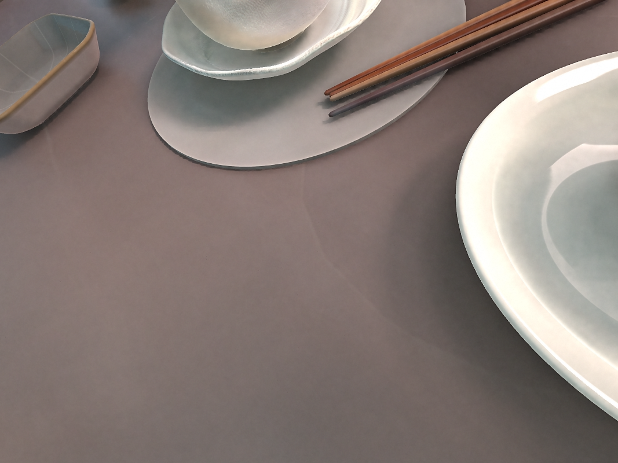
[request] So how far away from us is the light brown chopstick located at (439, 39) in this picture in millimetres? Format: JSON
[reply] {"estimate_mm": 226}
[request] Give the 3D distance separating the grey rectangular dish located at (28, 62) and the surface at (419, 358). [millimetres] Format: JSON
[reply] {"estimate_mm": 642}
[request] depth of the dark chopstick located at (499, 38)
[millimetres] Format: JSON
[reply] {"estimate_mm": 216}
[request] Guess how far the surface at (419, 358) is from the lens. [millimetres] Format: JSON
[reply] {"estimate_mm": 145}
[request] The surface at (140, 279) closer than 390 mm to the lens? Format: JSON
[reply] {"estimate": true}
